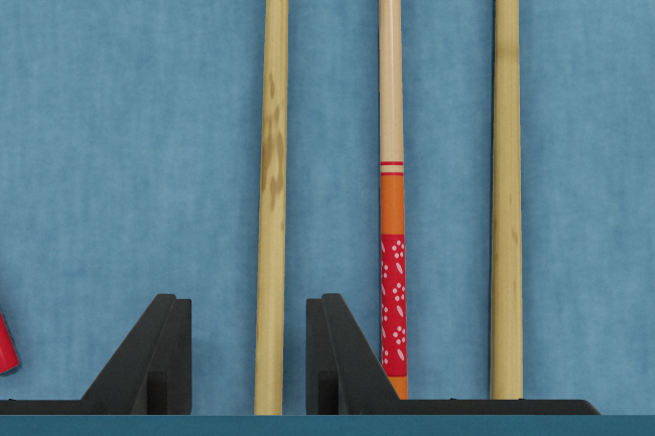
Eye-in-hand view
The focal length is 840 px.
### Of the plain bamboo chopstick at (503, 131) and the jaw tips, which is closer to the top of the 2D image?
the plain bamboo chopstick at (503, 131)

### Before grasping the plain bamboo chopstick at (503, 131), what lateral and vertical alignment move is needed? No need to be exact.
6 cm to the right / 4 cm up

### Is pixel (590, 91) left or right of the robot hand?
right

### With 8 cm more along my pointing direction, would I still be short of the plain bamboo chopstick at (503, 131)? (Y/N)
N

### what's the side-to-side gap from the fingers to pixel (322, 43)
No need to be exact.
2 cm to the right

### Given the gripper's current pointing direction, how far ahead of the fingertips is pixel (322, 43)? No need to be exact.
around 5 cm

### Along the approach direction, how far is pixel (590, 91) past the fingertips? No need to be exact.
around 5 cm

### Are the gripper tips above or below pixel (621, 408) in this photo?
above

